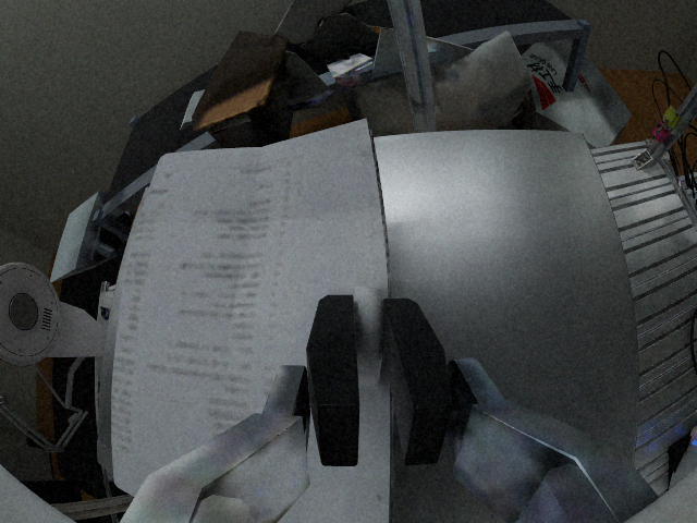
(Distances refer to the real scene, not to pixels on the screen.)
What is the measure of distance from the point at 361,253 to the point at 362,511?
0.10 meters

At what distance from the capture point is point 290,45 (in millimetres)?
934

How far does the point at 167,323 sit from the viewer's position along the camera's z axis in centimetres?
13.4

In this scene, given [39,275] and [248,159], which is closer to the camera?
[248,159]

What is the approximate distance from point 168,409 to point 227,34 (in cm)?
160.7

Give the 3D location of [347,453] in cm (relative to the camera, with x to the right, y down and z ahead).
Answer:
(0.0, 3.4, 4.6)

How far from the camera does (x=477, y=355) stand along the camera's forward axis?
0.15 meters

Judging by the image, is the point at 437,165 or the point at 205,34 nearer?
the point at 437,165

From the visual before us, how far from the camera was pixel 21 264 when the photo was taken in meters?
0.36

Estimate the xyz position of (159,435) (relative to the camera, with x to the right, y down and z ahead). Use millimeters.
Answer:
(-92, 85, 112)

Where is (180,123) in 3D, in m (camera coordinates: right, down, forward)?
(-0.628, -0.514, 0.935)

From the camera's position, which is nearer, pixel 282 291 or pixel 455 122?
pixel 282 291

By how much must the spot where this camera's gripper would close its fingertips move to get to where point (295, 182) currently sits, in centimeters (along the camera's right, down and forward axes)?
(-3.4, -6.0, 5.6)

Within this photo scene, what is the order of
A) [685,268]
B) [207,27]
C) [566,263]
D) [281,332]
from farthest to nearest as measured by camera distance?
[207,27]
[685,268]
[566,263]
[281,332]

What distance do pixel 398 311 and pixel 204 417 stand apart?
0.10m

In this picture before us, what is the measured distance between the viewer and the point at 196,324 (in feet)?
0.44

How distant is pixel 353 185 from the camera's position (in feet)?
0.48

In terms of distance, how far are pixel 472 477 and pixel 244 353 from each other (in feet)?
0.36

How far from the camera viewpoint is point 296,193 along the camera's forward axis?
0.15m

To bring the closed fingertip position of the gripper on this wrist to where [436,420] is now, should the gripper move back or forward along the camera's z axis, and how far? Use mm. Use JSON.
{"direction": "back", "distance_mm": 55}

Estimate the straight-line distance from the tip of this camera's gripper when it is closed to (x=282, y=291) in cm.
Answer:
4.9

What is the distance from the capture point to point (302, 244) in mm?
143

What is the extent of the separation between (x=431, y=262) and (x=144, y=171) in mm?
1111

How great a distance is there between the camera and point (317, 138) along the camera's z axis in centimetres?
15.8

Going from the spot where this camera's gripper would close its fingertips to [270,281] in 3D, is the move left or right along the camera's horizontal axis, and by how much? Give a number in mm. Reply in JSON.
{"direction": "left", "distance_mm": 42}

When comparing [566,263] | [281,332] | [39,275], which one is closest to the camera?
[281,332]

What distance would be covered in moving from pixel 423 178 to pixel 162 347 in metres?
0.19
